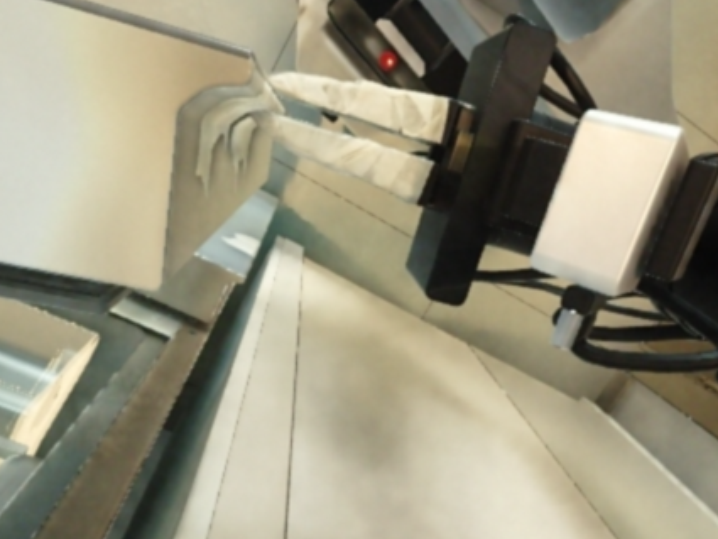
Let me know the depth of the spot at pixel (340,63). Measure in mm.
=> 959 millimetres
The spot at pixel (495,350) is how far from the camera, in mm?
=> 1416 millimetres
Which sits further from the lens, the spot at pixel (282,227) or the spot at pixel (397,125)?
=> the spot at pixel (282,227)
What's the difference between how far the spot at pixel (686,130) is and how far the spot at pixel (4,286) is from the camera, in mm?
=> 1193 millimetres
